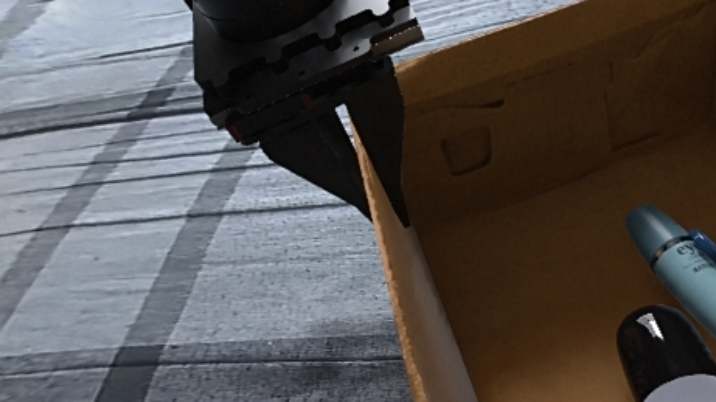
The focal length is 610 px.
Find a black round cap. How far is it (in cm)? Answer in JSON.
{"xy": [659, 382], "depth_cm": 24.0}
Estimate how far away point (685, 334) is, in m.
0.252
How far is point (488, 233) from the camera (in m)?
0.360
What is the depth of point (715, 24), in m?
0.339
